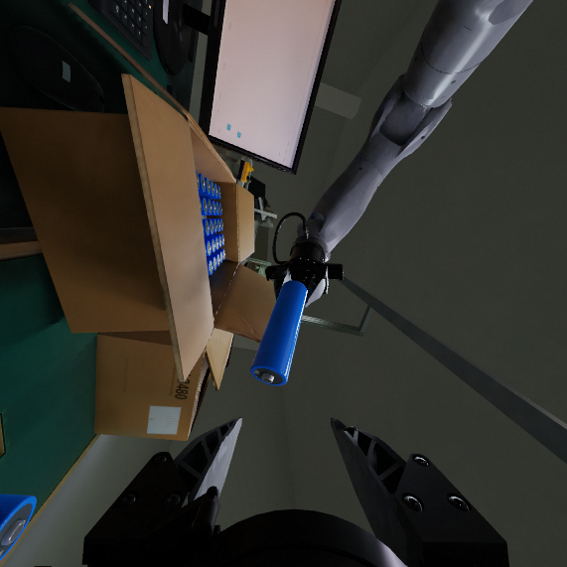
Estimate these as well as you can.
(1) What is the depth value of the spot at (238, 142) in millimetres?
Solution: Around 572 mm.
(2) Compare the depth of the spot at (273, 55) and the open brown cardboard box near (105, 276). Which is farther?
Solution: I think the spot at (273, 55).
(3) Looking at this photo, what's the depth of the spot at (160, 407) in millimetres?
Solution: The camera is 505 mm from the spot at (160, 407).
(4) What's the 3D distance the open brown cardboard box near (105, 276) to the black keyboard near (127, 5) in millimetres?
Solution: Looks like 461 mm.
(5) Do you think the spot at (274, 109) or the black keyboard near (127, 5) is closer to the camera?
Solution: The black keyboard near (127, 5) is nearer.
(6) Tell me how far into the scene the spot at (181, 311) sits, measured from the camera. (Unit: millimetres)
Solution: That's 187 mm.
